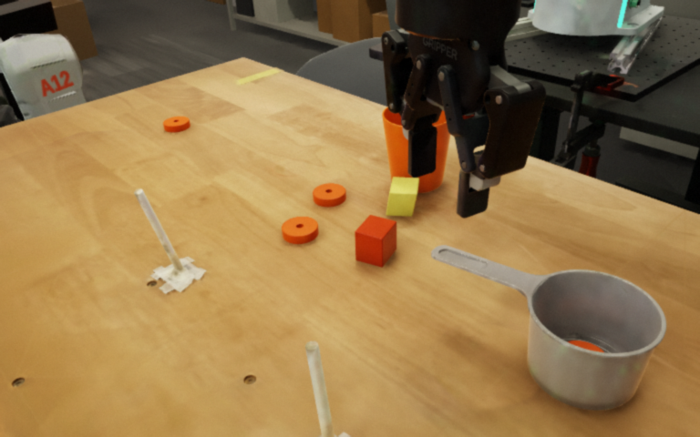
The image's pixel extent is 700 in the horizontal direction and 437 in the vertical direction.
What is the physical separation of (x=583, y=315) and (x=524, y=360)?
0.057 meters

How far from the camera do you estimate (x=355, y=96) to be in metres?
0.907

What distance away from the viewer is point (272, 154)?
2.459 feet

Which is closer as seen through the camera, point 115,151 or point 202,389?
point 202,389

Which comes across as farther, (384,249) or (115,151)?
(115,151)

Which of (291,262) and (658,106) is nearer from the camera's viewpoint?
(291,262)

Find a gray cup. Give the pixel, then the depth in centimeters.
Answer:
(623, 329), 42.4 centimeters

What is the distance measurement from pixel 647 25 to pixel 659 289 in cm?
56.6

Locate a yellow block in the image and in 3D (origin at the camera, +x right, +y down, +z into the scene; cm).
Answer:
[398, 204], at (5.0, -1.5, 60.1)

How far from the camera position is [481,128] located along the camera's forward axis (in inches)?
14.42

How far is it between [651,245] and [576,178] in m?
0.135

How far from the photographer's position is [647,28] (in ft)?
2.935

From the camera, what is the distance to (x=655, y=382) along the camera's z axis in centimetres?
41.0

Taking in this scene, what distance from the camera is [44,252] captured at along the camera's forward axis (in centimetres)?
58.5

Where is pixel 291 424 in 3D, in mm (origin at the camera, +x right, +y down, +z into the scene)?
(-40, 140, 395)

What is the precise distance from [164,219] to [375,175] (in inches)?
9.60

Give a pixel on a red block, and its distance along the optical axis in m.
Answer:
(382, 229), 0.531 m

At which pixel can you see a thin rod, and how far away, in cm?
(184, 278), 53.4 cm

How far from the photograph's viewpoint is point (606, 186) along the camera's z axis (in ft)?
2.104

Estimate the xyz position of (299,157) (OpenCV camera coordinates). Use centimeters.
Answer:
(-6.4, -7.8, 73.9)

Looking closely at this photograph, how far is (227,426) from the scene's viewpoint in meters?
0.397

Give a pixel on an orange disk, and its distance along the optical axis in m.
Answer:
[303,235], 0.571 m
